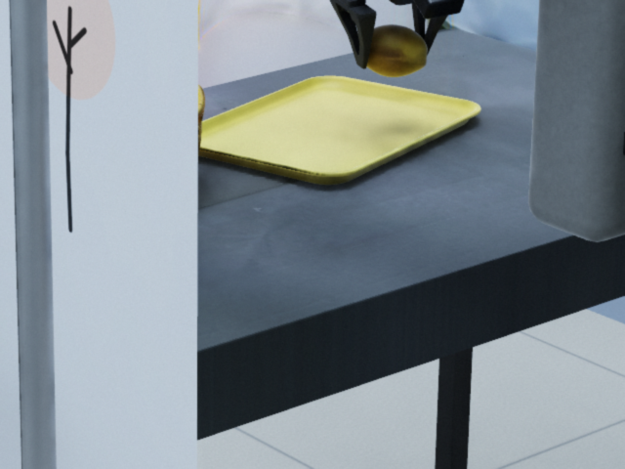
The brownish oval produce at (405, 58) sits 8 feet from the camera.
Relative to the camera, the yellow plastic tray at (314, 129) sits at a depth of 8 feet.
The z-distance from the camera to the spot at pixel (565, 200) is 7 feet.
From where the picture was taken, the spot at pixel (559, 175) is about 7 feet away.
